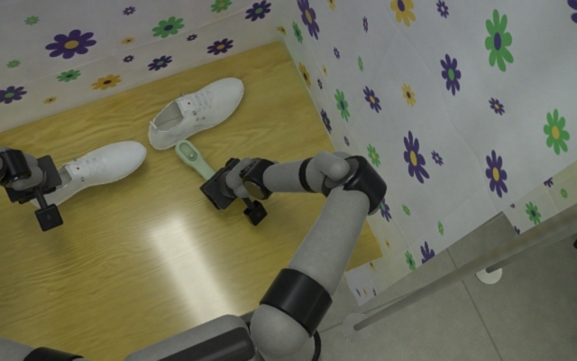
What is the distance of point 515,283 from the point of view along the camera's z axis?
2.29 meters

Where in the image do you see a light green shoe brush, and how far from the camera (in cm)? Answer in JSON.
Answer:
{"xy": [187, 152], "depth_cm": 150.5}

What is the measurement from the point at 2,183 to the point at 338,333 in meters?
1.32

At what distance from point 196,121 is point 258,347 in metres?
0.75

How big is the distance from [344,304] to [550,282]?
736 millimetres

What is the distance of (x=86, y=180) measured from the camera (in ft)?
4.55

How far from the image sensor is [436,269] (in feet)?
7.49

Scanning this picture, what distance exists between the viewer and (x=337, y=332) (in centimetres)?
218.6

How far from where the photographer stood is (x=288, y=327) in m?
0.88

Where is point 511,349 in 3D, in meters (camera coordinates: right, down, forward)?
(0.753, 0.571, 2.219)

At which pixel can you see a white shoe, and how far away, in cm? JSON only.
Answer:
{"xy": [172, 124], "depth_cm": 155.6}

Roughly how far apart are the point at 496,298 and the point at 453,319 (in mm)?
172

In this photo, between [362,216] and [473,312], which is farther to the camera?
[473,312]

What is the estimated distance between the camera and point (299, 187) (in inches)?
45.77

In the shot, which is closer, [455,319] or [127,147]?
[127,147]

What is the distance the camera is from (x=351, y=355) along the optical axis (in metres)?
2.17

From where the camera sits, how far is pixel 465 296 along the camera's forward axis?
7.419 ft

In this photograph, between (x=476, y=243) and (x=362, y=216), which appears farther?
(x=476, y=243)

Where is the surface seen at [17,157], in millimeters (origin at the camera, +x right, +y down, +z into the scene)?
(-483, -41, 1173)
